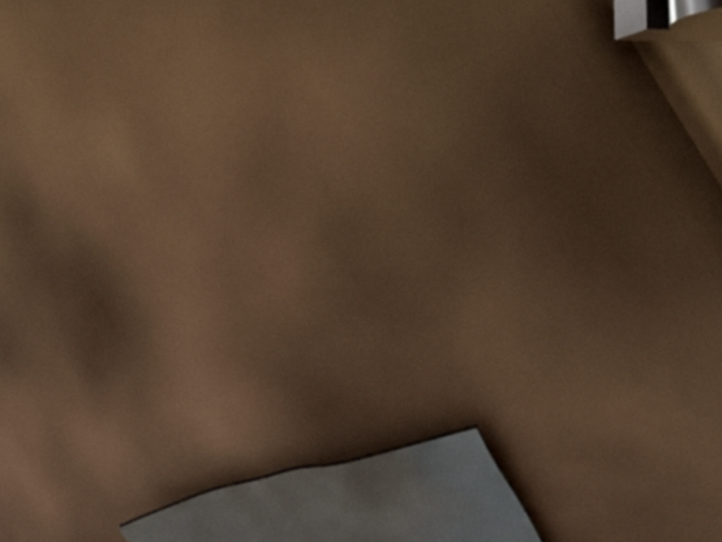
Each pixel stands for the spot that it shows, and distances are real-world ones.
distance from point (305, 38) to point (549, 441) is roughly 5.3 centimeters
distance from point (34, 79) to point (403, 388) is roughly 7.5 centimeters
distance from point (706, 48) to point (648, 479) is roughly 4.5 centimeters
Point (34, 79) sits 12.4 centimeters from the camera.
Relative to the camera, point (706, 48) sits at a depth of 8.4 centimeters.
